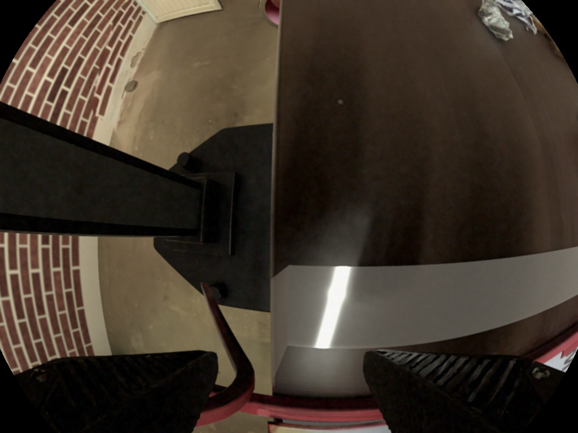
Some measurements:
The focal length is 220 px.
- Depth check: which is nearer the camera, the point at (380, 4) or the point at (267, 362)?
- the point at (380, 4)
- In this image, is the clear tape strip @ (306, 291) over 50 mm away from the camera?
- yes
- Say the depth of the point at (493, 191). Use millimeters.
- roughly 96 mm
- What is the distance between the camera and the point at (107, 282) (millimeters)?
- roughly 1074 mm
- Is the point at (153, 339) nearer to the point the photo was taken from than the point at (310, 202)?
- no
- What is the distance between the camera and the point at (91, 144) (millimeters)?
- roughly 219 mm
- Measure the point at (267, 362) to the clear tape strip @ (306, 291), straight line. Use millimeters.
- roughly 991 mm
